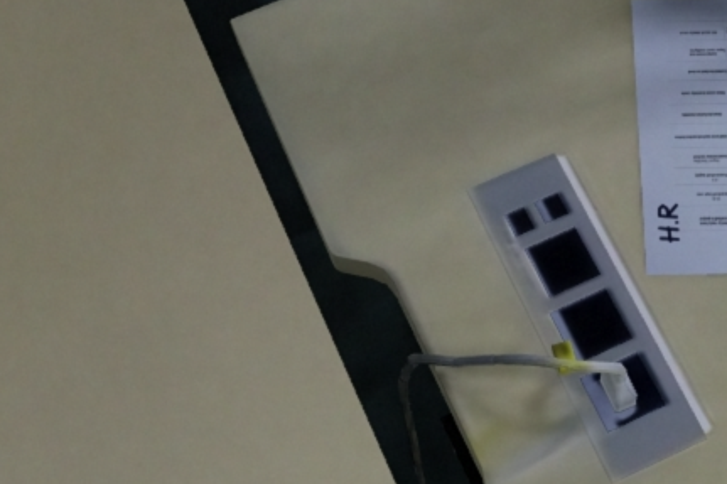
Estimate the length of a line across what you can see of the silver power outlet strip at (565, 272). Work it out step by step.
Real size ≈ 21.1 cm
Edge pixels: (514, 170), (659, 462)
Size in pixels = √((659 - 514)² + (462 - 170)²) = 326 px
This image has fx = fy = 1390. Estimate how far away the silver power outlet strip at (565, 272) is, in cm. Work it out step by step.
Depth = focal length × real size / size in pixels = 1390 × 21.1 / 326 = 90.0 cm
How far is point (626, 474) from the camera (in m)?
0.824
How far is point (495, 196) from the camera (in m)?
0.909
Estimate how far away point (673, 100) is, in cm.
93.9
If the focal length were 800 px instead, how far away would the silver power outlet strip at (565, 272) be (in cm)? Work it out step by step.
Depth = focal length × real size / size in pixels = 800 × 21.1 / 326 = 51.8 cm
